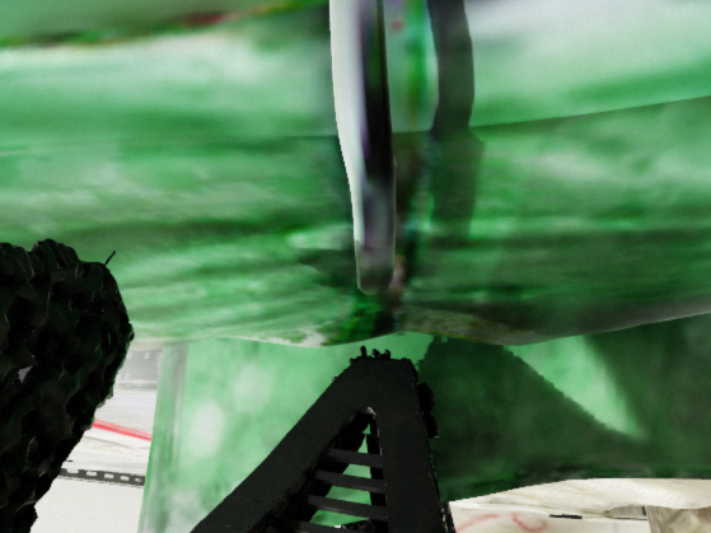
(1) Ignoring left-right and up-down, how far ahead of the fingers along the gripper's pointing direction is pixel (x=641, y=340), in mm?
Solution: About 48 mm.
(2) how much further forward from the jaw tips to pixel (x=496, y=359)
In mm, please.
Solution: About 48 mm.
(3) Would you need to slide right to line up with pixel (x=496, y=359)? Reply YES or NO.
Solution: YES.
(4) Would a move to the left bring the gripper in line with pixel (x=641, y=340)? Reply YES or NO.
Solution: NO.
